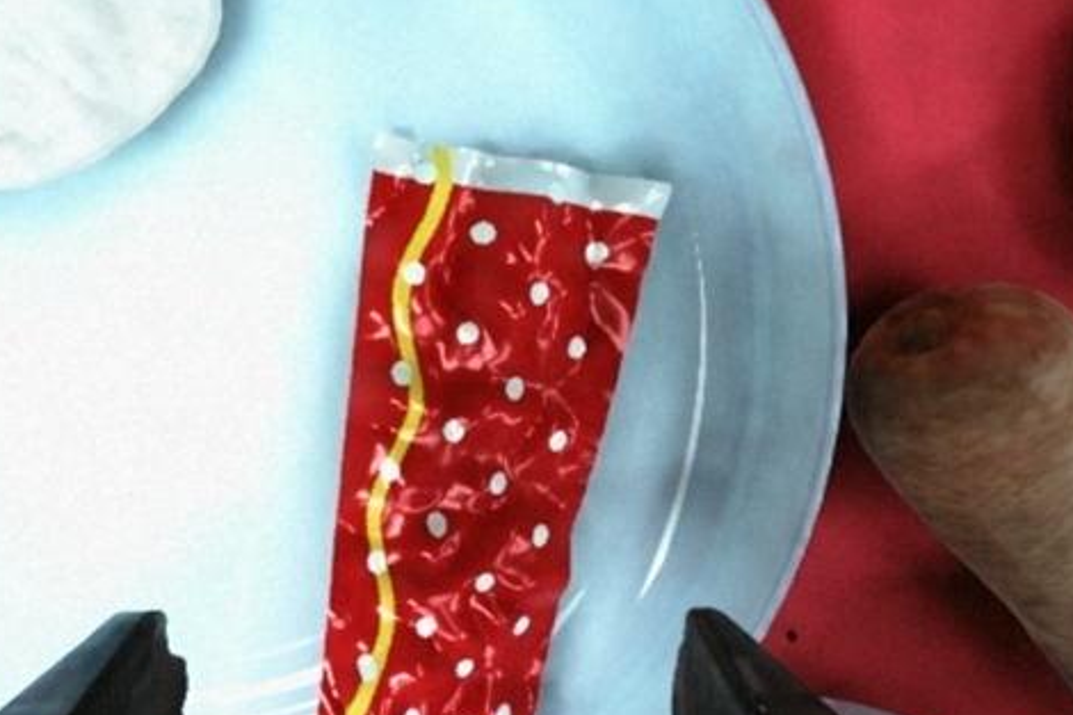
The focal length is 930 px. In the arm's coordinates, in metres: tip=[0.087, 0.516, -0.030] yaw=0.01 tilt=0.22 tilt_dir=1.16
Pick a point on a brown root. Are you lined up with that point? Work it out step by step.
Brown root: at (1021, 391)
Spot straight below the gripper: (405, 479)
Error right in the picture ~ 0.080 m
Error up in the picture ~ 0.015 m
Picture right, in the arm's axes = (cos(yaw), sin(yaw)) = (cos(0.01), sin(0.01)) = (1.000, 0.010)
Picture up, in the arm's axes = (-sin(yaw), cos(yaw)) = (-0.010, 1.000)
Move = error right * picture right + error up * picture up = 0.080 * (1.000, 0.010) + 0.015 * (-0.010, 1.000) = (0.080, 0.016) m
Target = tip + move = (0.087, 0.516) + (0.080, 0.016) = (0.167, 0.532) m
Length of the move = sqrt(0.080**2 + 0.016**2) = 0.082 m
Lined up (within 0.02 m)? 0.082 >= 0.02, so no
